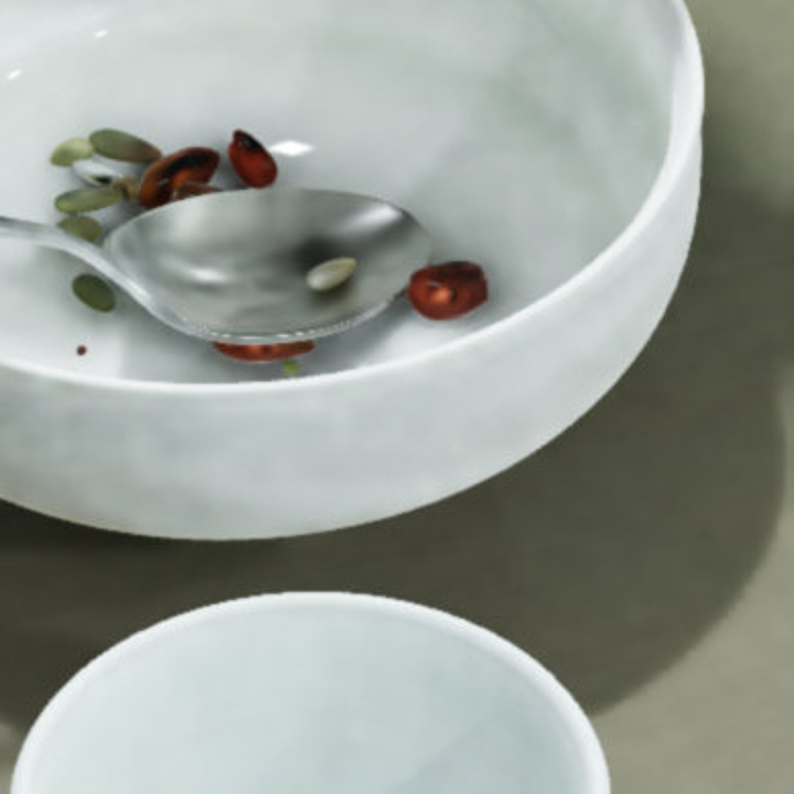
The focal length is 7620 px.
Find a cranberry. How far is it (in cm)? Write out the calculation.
Location: (452, 284)
Endpoints: (406, 295), (487, 286)
Apparent size = √((487 - 406)² + (295 - 286)²) = 81 px
Actual size ≈ 1.4 cm
Depth = focal length · actual size / apparent size = 7620 · 1.4 / 81 = 131.7 cm
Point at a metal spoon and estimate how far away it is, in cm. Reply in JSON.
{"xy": [258, 243], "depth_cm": 135.3}
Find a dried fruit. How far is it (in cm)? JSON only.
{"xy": [170, 186], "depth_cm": 136.1}
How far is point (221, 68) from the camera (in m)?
1.381
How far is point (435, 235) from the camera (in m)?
1.353
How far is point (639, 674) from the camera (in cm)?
128.2
